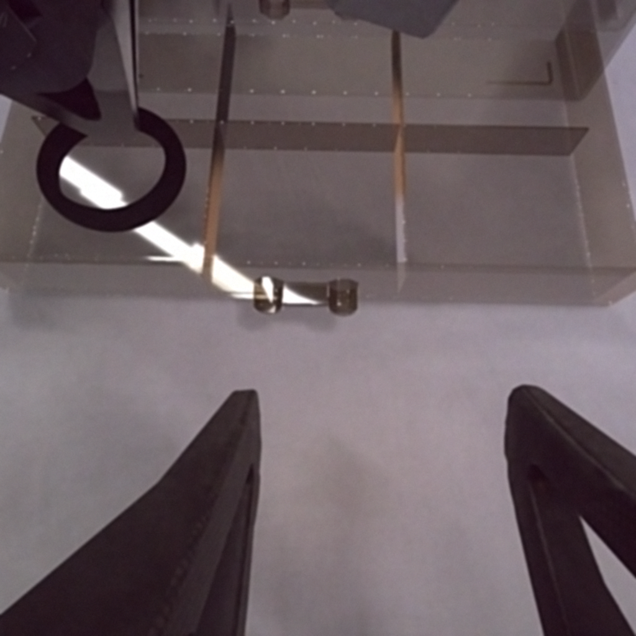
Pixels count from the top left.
the black ring at (56, 142) camera range: 167mm
range to pixel (577, 495): 78mm
d(pixel (617, 507), the black ring at (56, 142)): 179mm
camera range to pixel (182, 318): 194mm
